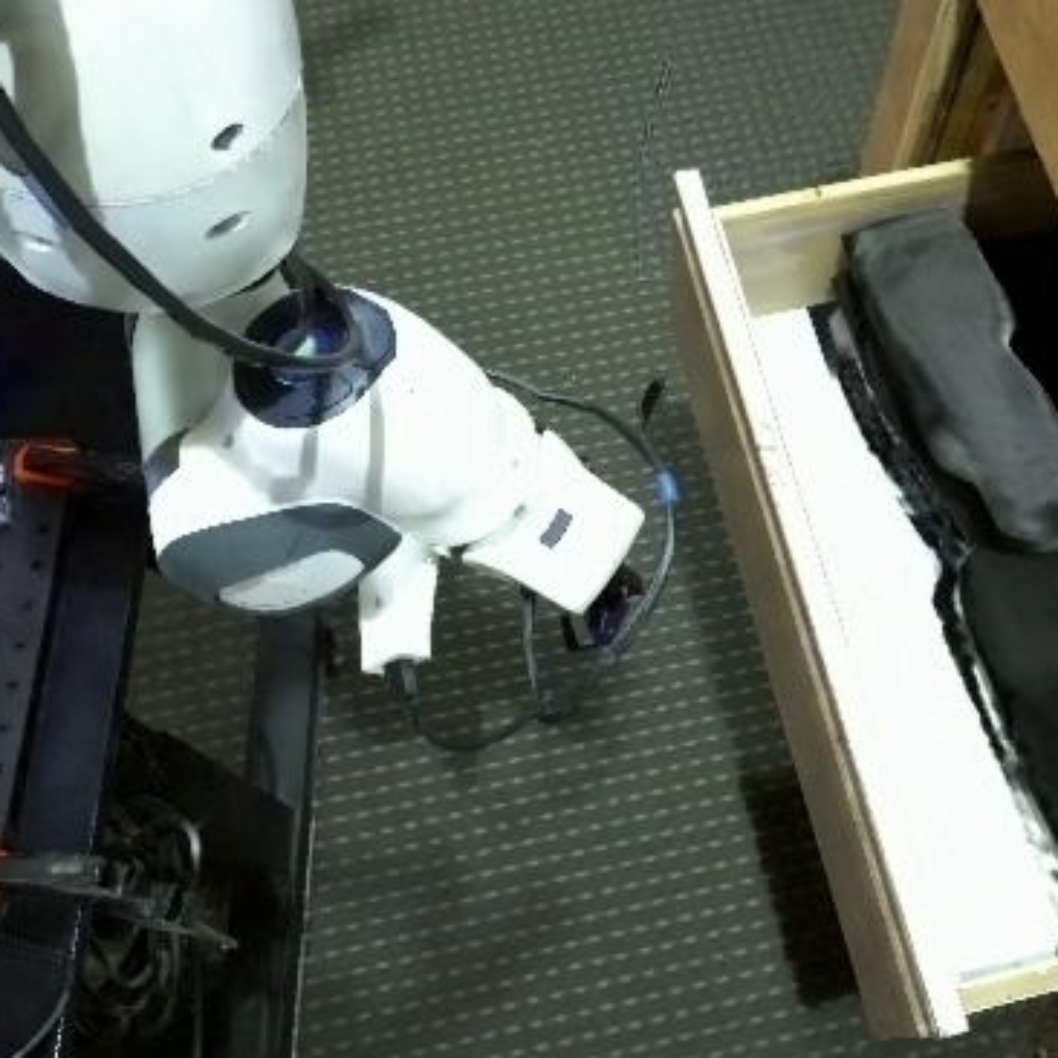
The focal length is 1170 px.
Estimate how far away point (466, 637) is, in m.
1.513
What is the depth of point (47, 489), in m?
0.748
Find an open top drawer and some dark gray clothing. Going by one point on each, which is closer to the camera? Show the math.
Open top drawer: pixel (886, 816), depth ≈ 69.6 cm
Dark gray clothing: pixel (949, 359), depth ≈ 87.7 cm
Comparison: 69.6 < 87.7
Closer: open top drawer
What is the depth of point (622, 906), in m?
1.390
